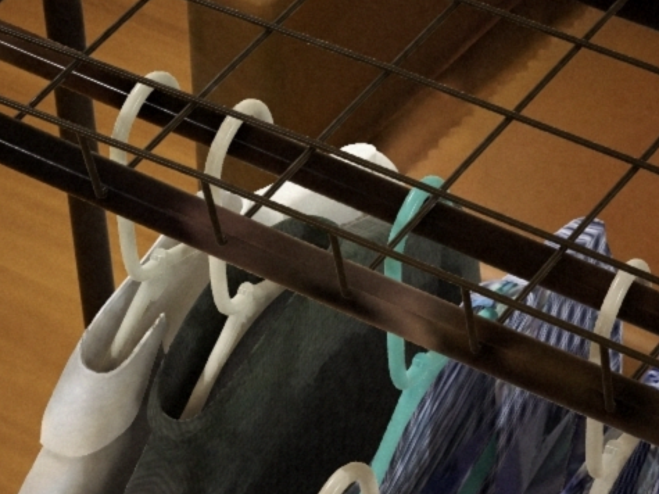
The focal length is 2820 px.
The white hanger located at (243, 317) lies at roughly 1.23 m from the camera.
Of the two, the teal plastic hanger located at (404, 382) and the clothes rack located at (525, 367), the farther is the teal plastic hanger.
The point at (346, 21) appears at a camera distance of 2.63 m.
The depth of the point at (573, 13) is 2.91 m.
The distance from the white hanger located at (243, 317) to the teal plastic hanger located at (404, 382) is 0.09 m.
In this photo, of the point at (347, 7) and the point at (133, 292), the one closer to the camera is the point at (133, 292).
The distance between the camera and the point at (457, 64) comes out to 2.85 m.
